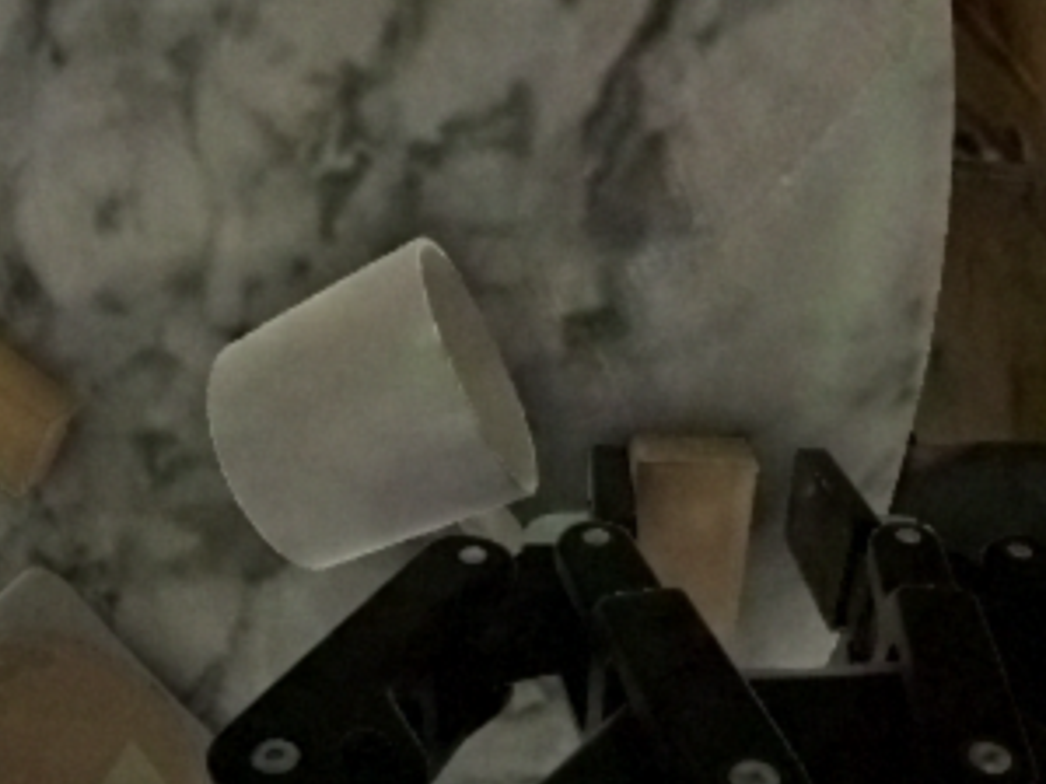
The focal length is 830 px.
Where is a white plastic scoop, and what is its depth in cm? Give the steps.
Pixel: (369, 453)
Endpoints: (305, 301), (422, 535)
Apparent size = sqrt((422 - 305)^2 + (535 - 301)^2) = 262 px
Real size: about 4.5 cm
Depth = focal length * real size / apparent size = 830 * 4.5 / 262 = 14.3 cm
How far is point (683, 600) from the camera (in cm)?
10.0
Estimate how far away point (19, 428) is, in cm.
16.6
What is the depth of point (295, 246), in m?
0.165
